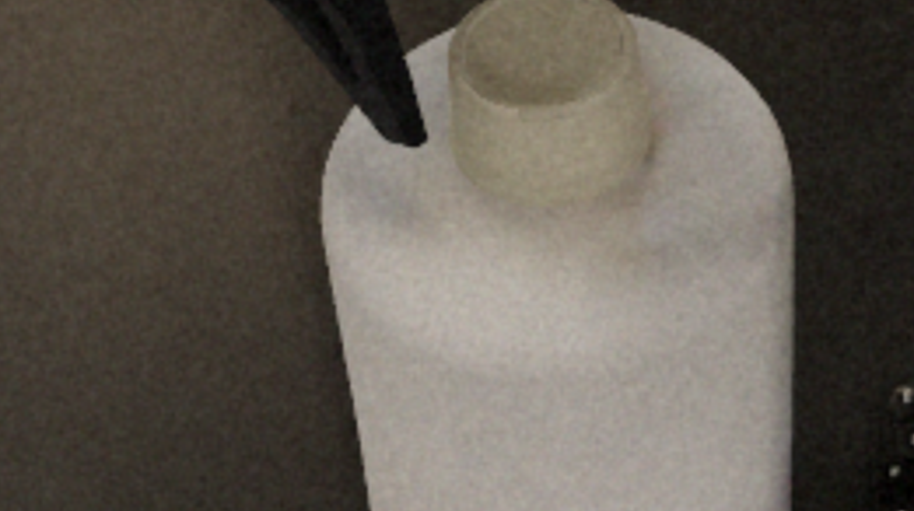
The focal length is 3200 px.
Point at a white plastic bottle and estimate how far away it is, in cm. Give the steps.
Location: (569, 481)
Endpoints: (357, 419), (791, 384)
Size in pixels = √((791 − 357)² + (419 − 384)²) = 435 px
Actual size ≈ 9.0 cm
Distance from the camera = focal length × actual size ÷ size in pixels = 3200 × 9.0 ÷ 435 = 66.2 cm
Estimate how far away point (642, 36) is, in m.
0.65
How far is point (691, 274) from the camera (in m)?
0.61
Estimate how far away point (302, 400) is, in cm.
80.5
